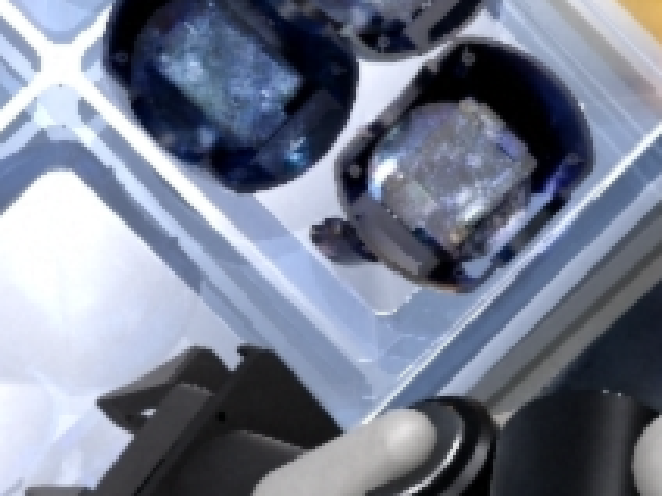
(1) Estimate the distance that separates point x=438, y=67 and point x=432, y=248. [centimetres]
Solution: 7
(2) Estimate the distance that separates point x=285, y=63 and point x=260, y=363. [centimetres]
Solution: 24
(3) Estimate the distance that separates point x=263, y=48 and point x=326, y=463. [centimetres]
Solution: 32
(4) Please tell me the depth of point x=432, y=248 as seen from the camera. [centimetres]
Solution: 183
